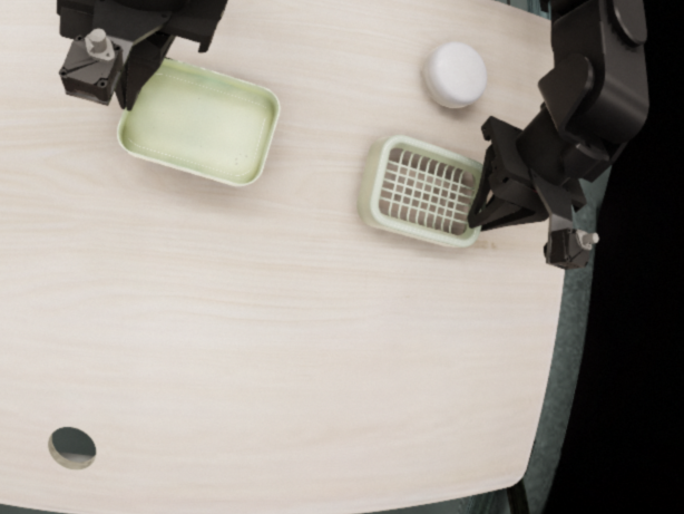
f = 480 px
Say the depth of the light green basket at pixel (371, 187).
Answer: about 17 inches
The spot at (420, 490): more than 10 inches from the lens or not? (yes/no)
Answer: yes
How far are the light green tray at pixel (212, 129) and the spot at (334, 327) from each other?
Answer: about 9 inches
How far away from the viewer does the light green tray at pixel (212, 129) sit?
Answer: about 15 inches
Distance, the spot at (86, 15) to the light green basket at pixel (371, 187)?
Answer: about 11 inches
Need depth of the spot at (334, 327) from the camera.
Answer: about 18 inches
